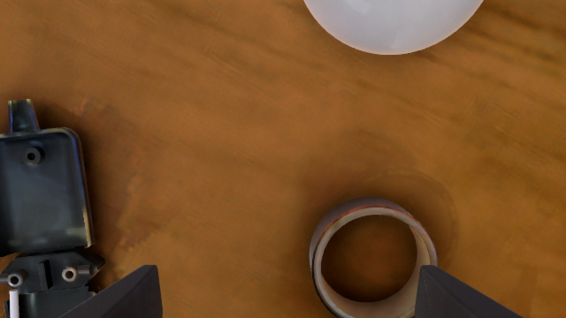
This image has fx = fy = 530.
How far off is the surface at x=408, y=91 from whoever took this picture? Reply in plain English.
About 18.8 cm from the camera.
The surface at x=286, y=147 to the tape roll at pixel x=333, y=300, how far? Reply in plain English.
~5.6 cm
What's the camera's distance to the surface at x=286, y=147? Reply in plain English.
About 19.0 cm from the camera.
Less than 10 cm from the camera: is that where the surface at x=12, y=7 is? Yes or no?
no
Estimate depth: the surface at x=513, y=94. Reply in plain English.
I'd say 18.8 cm.
The surface at x=408, y=91 from the surface at x=12, y=7, distance? Reply in plain English.
That's roughly 14.3 cm.
